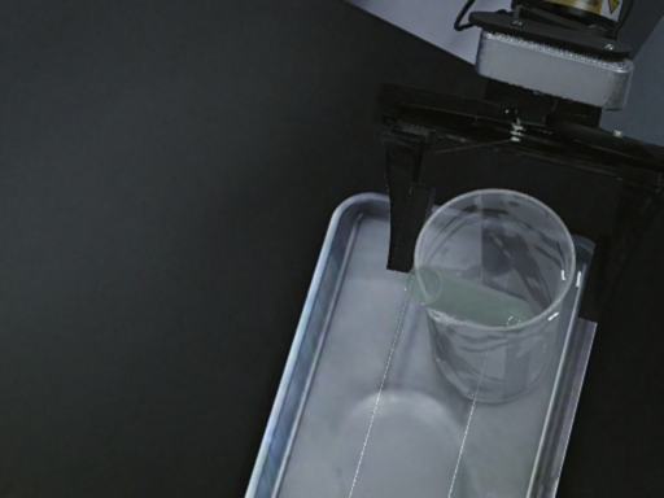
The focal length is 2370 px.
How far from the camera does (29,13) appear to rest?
53.41 inches

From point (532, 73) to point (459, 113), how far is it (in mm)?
85

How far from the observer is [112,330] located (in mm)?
1256

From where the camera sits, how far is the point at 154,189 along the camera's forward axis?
51.05 inches

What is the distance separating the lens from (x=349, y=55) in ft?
4.374

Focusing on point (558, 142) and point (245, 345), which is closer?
point (558, 142)

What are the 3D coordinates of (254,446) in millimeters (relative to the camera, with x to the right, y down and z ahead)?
(-40, 102, 1220)

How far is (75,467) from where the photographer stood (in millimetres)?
1219

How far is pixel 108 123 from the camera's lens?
1318 millimetres

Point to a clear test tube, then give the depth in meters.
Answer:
[416, 285], 1.093 meters

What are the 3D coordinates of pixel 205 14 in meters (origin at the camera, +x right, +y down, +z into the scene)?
(-0.072, -0.134, 1.351)

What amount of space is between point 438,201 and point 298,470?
17.4cm

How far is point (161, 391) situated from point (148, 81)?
19.3 cm

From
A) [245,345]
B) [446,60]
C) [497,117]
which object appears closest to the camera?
[497,117]

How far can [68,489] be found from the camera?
1.213 m

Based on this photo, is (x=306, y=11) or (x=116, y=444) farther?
(x=306, y=11)

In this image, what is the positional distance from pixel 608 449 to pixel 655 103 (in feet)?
3.475

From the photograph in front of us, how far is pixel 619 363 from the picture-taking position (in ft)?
4.048
